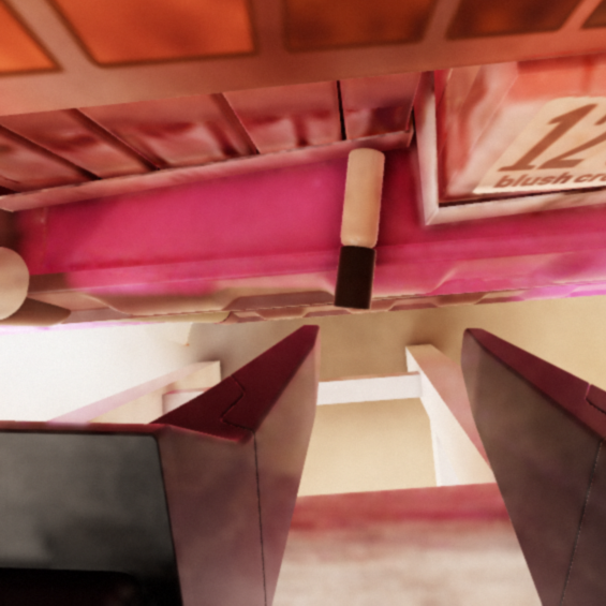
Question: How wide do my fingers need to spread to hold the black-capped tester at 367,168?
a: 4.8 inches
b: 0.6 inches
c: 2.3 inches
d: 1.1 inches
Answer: b

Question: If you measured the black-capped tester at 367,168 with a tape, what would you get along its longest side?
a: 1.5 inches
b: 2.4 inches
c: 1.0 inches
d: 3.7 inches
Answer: a

